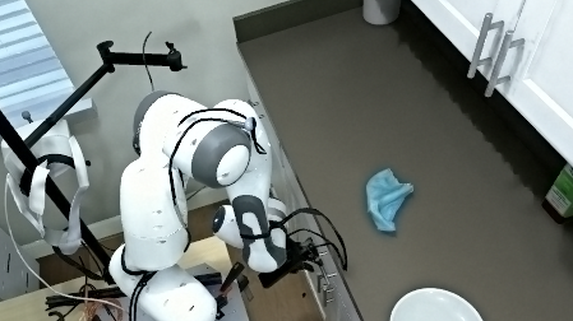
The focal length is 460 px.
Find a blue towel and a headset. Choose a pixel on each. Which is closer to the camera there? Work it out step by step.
Blue towel: pixel (380, 190), depth: about 126.8 cm
Headset: pixel (64, 144), depth: about 104.4 cm
Depths: 104.4 < 126.8
Answer: headset
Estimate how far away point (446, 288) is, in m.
1.10
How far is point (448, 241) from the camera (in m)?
1.17
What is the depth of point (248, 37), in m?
1.78
